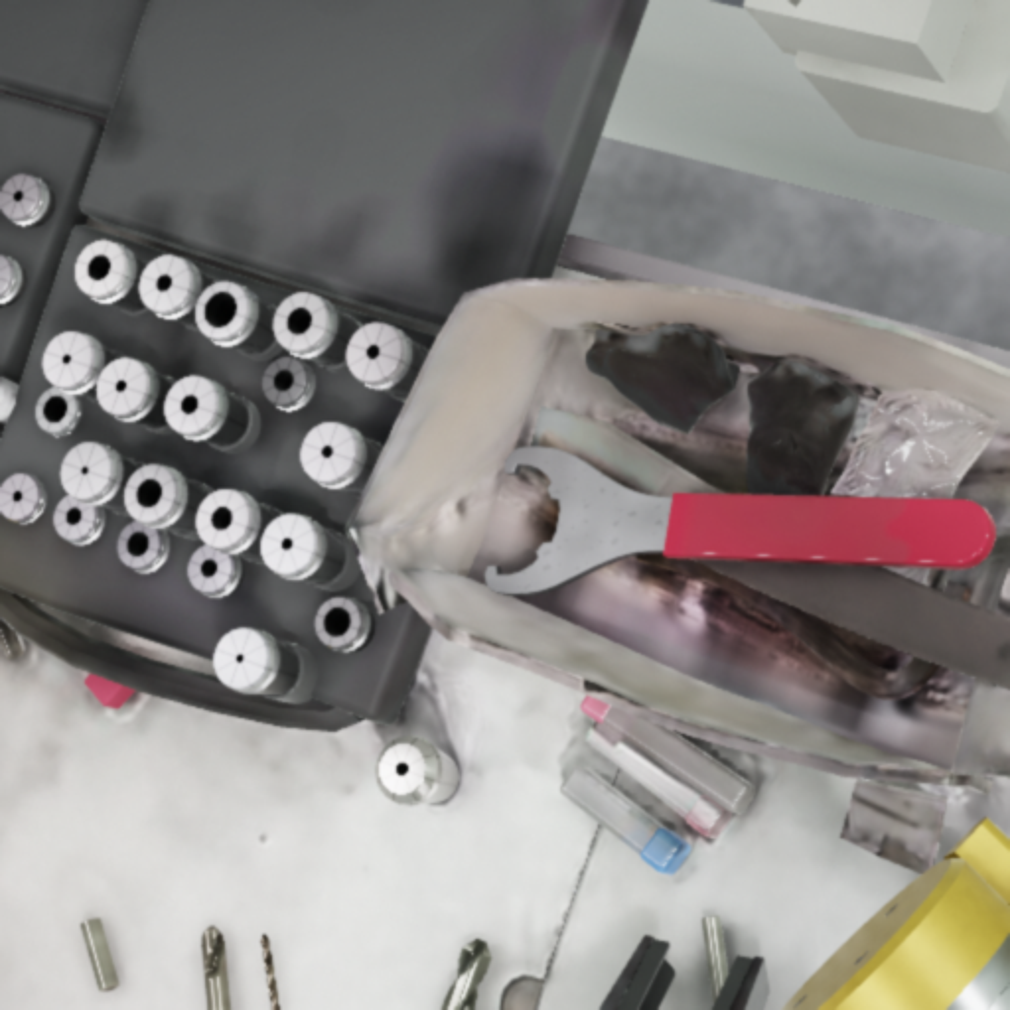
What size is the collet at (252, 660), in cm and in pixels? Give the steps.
True size ~ 4.1 cm
Endpoints: (213, 660), (297, 660)
Size in the image = 297 - 213 = 84 px
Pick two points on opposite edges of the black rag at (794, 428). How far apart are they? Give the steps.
True size ~ 4.3 cm
Endpoints: (749, 427), (849, 430)
Size in the image = sqrt((849 - 749)**2 + (430 - 427)**2) = 100 px
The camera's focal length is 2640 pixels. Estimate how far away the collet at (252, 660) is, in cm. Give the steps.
Distance = focal length * true size / size in the image = 2640 * 4.1 / 84 = 128.9 cm
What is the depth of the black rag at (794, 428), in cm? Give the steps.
Distance = focal length * true size / size in the image = 2640 * 4.3 / 100 = 113.5 cm
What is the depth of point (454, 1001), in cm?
119.6
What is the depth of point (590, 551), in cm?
119.5
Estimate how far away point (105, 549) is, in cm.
129.8
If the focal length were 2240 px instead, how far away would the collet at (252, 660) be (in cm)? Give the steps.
Distance = focal length * true size / size in the image = 2240 * 4.1 / 84 = 109.3 cm
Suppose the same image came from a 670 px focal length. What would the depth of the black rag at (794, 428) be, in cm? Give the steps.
Distance = focal length * true size / size in the image = 670 * 4.3 / 100 = 28.8 cm
